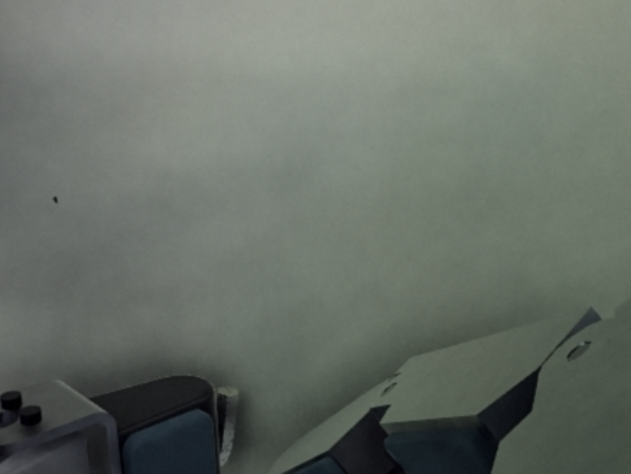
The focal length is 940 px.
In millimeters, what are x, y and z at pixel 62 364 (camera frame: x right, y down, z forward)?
(-53, 27, 199)

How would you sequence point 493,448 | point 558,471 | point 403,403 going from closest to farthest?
point 558,471 → point 493,448 → point 403,403

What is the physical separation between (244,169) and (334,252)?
0.025m

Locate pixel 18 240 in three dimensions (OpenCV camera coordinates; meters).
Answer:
(-0.060, 0.001, 0.191)

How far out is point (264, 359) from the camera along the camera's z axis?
0.200 meters

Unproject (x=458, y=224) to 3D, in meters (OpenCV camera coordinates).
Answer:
(0.029, -0.003, 0.193)

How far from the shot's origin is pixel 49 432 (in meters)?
0.161

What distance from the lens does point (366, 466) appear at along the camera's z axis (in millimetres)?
175

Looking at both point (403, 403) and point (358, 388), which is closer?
point (403, 403)

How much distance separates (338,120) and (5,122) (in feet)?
0.215

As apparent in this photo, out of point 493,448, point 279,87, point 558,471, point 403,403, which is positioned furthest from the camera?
point 279,87

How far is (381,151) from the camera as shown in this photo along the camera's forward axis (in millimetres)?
188

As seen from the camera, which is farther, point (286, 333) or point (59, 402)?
point (286, 333)

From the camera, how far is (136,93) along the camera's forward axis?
0.601ft

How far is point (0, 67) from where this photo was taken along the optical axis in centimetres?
18.1

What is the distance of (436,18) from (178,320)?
3.19 inches

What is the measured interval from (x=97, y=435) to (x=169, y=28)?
0.255 ft

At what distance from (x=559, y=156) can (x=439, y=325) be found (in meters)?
0.043

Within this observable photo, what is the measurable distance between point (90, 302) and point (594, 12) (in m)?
0.117

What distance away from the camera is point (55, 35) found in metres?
0.180

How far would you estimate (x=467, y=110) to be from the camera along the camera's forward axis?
18.6 cm

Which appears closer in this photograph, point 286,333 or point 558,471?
point 558,471

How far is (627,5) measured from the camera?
18.1 centimetres
